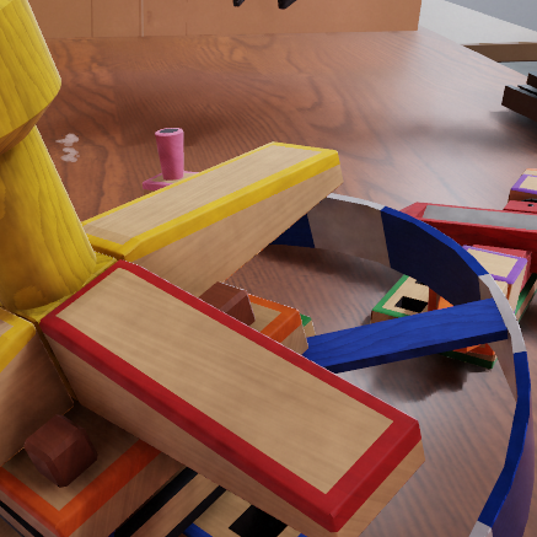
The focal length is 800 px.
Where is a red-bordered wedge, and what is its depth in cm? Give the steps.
Position in the image: (194, 415)
Edges: (188, 466), (264, 335)
Size in the image = √((264 - 188)² + (466 - 335)²) = 151 px
Actual size ≈ 3.7 cm
Distance from the camera = focal length · actual size / size in the image = 800 · 3.7 / 151 = 19.6 cm
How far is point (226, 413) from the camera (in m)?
0.180
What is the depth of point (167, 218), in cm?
24.4
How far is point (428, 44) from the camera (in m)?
1.088
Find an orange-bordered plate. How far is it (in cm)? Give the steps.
Position in the image: (66, 478)
Edges: (38, 429), (126, 519)
Size in the image = √((126 - 38)² + (519 - 429)²) = 126 px
Actual size ≈ 3.4 cm
Distance from the camera = focal length · actual size / size in the image = 800 · 3.4 / 126 = 21.6 cm
